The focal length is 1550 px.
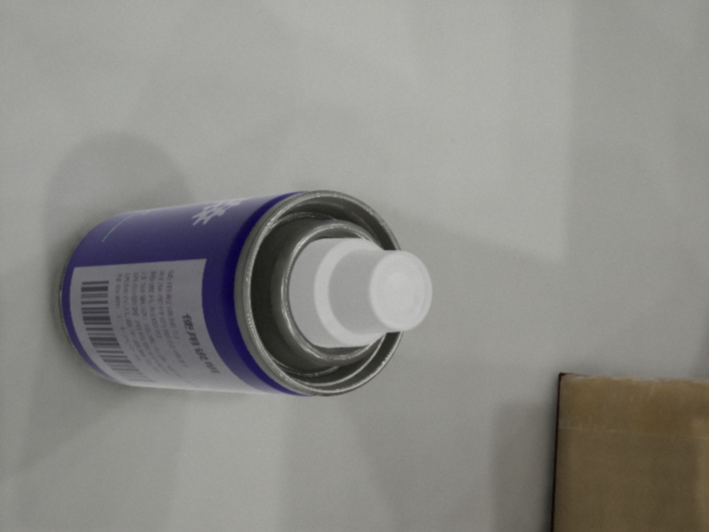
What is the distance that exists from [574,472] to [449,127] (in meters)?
0.118

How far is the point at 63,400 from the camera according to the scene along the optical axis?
1.326ft

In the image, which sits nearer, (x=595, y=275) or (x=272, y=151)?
(x=272, y=151)

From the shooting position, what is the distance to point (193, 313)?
346 mm

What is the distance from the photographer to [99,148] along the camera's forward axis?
41.3 cm

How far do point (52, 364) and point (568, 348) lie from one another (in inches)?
7.37

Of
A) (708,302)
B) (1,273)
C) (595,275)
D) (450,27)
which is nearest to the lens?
(1,273)

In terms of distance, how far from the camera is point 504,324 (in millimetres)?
499

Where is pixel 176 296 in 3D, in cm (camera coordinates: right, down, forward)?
(-4.0, 0.7, 35.1)

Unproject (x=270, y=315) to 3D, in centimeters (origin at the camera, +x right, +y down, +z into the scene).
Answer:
(-1.8, 1.1, 33.7)

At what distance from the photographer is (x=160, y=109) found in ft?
1.392

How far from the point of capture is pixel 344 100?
463mm

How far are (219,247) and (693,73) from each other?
0.272 m

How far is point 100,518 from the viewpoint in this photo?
409 mm

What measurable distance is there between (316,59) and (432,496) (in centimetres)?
13.8

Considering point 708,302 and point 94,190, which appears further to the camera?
point 708,302

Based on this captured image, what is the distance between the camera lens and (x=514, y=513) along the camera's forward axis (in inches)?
19.64
